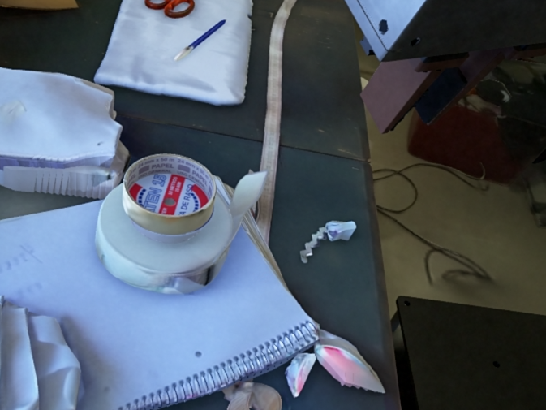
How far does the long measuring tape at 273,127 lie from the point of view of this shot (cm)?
71.8 cm.
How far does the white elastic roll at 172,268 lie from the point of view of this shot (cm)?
48.2 cm.
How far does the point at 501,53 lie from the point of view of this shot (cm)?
28.3 cm.
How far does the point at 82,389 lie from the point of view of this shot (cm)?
41.4 cm.
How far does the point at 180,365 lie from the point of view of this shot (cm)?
44.6 cm.
